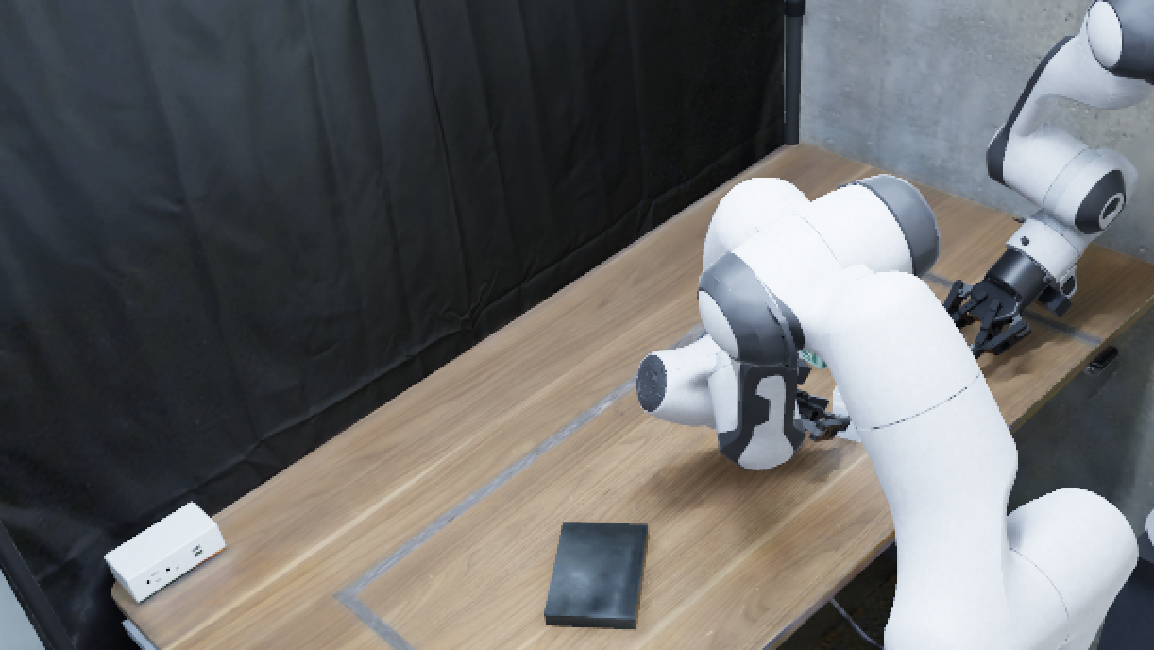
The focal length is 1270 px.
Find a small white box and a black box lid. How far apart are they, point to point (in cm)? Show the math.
Small white box: pixel (152, 560), depth ≈ 169.7 cm
Black box lid: pixel (614, 569), depth ≈ 161.0 cm
Offset across the image ≈ 61.4 cm
Depth offset = 169.7 - 161.0 = 8.7 cm
Straight-line distance = √(offset across the image² + depth offset²) = √(61.4² + 8.7²) = 62.0 cm
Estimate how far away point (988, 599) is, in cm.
100.8
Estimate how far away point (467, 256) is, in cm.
194.1
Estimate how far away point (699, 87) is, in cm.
214.4
